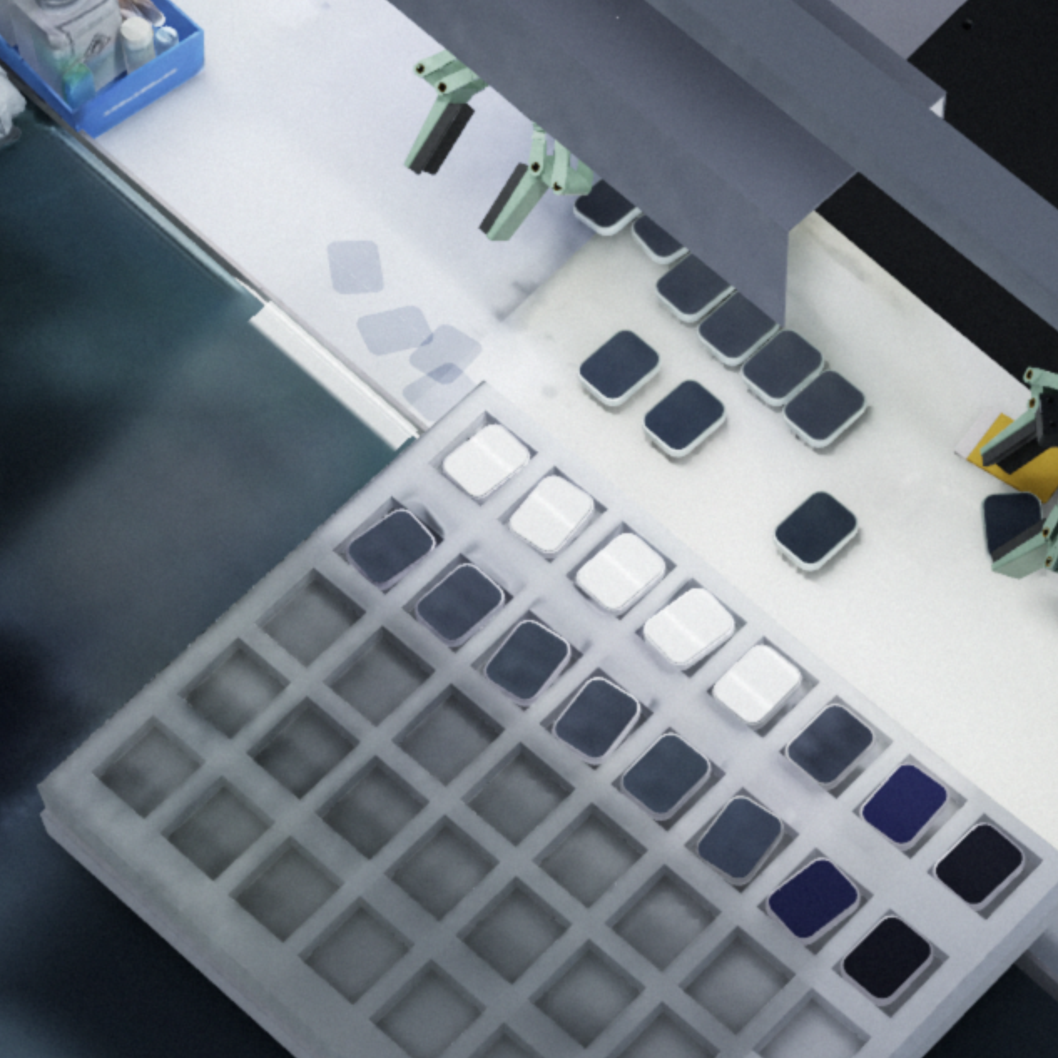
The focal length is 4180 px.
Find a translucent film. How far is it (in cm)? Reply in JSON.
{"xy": [445, 341], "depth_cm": 259.4}
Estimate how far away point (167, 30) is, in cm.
267.9
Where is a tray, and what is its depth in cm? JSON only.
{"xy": [535, 993], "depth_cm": 231.3}
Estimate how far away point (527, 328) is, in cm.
261.5
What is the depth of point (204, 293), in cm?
261.7
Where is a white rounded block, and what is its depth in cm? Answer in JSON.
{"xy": [684, 645], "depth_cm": 241.2}
